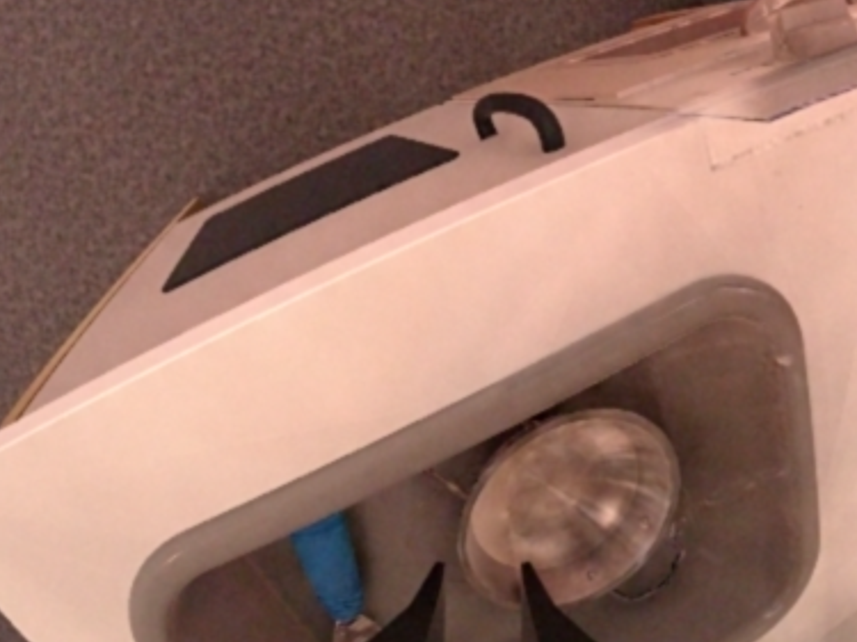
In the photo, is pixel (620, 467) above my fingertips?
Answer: yes
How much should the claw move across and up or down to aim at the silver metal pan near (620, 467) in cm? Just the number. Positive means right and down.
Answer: +5.9, -0.7
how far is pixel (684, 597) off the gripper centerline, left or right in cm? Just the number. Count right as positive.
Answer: +9.5
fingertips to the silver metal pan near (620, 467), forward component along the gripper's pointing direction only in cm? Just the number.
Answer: 9.1
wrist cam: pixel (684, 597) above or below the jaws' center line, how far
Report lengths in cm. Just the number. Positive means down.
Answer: +6.1
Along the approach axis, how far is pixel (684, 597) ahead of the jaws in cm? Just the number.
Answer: 9.2
